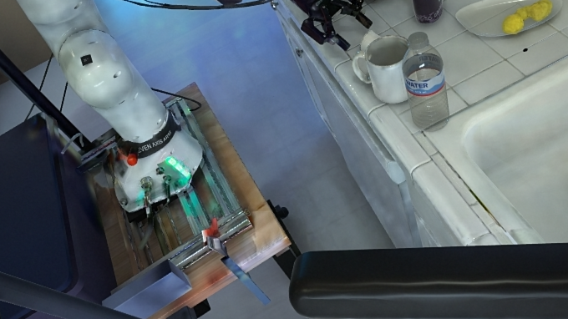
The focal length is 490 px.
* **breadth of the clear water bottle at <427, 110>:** 6.2 centimeters
